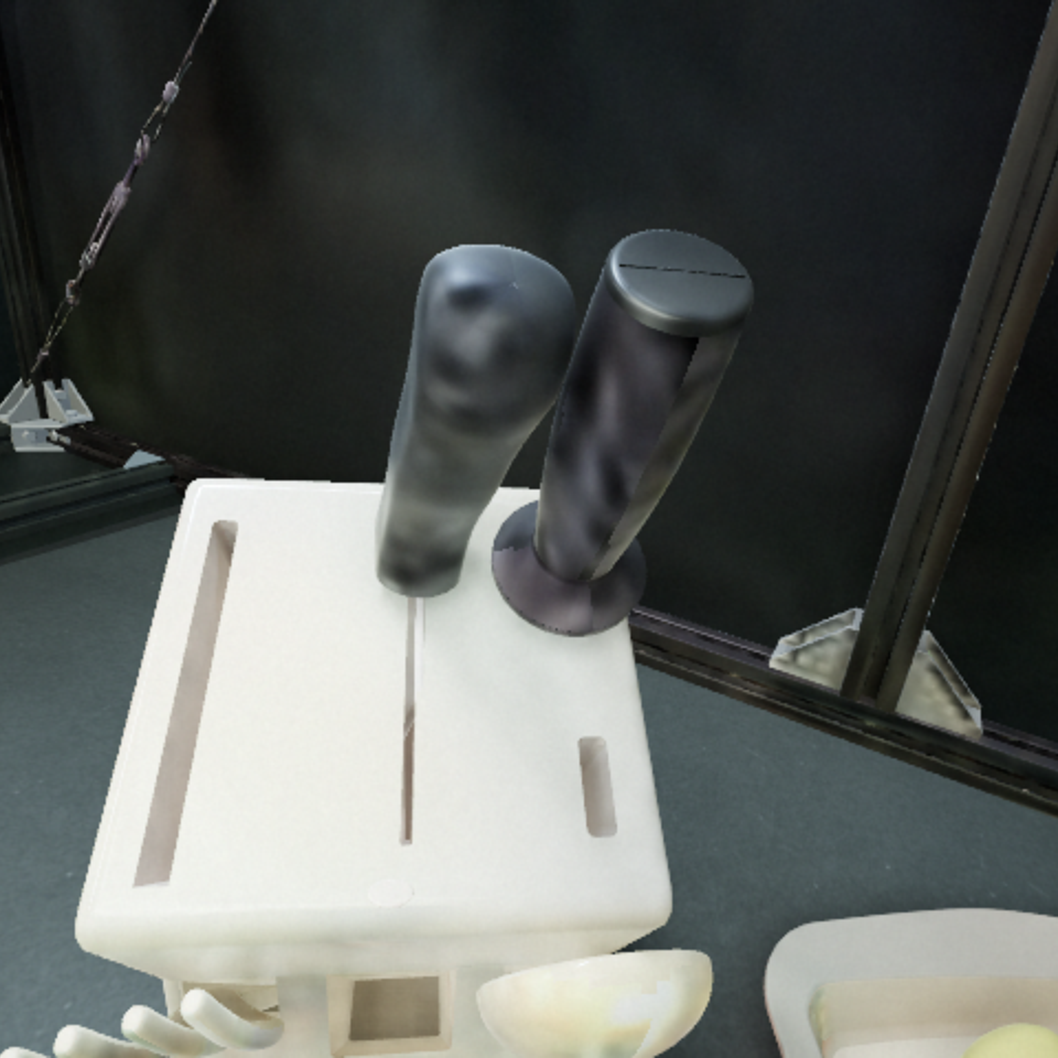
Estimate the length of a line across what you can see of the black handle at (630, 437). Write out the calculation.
Actual span ~ 1.5 cm
Edge pixels: (557, 408), (683, 458)
Span in the image = sqrt((683 - 557)**2 + (458 - 408)**2) = 136 px
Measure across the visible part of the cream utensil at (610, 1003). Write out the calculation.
Actual span ~ 2.7 cm
Edge pixels: (478, 1003), (707, 1003)
Span in the image = 707 - 478 = 229 px
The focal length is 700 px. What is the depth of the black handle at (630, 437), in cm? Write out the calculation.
Distance = focal length * actual span / span in the image = 700 * 1.5 / 136 = 7.7 cm
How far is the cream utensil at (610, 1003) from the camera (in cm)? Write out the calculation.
Distance = focal length * actual span / span in the image = 700 * 2.7 / 229 = 8.3 cm
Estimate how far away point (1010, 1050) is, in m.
0.142
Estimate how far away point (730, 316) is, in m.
0.062
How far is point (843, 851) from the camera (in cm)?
22.6
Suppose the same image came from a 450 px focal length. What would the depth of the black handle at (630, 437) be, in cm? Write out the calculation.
Distance = focal length * actual span / span in the image = 450 * 1.5 / 136 = 5.0 cm
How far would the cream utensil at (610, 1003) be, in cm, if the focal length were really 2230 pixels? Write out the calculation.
Distance = focal length * actual span / span in the image = 2230 * 2.7 / 229 = 26.3 cm
